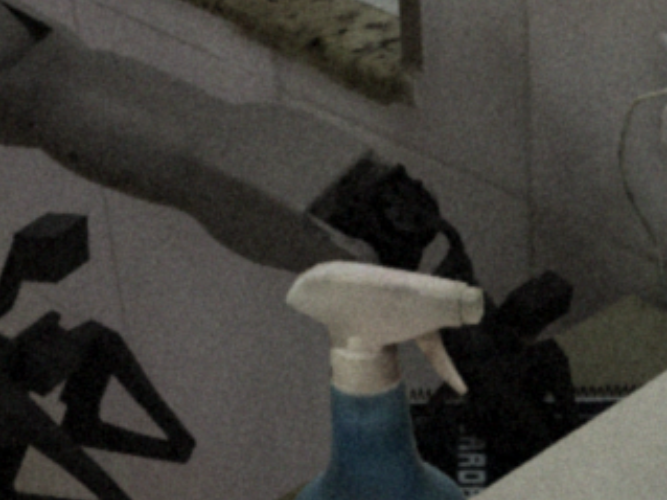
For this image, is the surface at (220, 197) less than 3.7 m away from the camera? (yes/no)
yes
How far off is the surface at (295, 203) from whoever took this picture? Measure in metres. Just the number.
1.44
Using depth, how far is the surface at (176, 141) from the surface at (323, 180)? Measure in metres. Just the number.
0.13
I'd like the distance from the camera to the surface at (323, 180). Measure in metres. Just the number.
1.46
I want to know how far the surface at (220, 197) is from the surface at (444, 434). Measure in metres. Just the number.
0.24
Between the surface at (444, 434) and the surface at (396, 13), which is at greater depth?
surface at (396, 13)
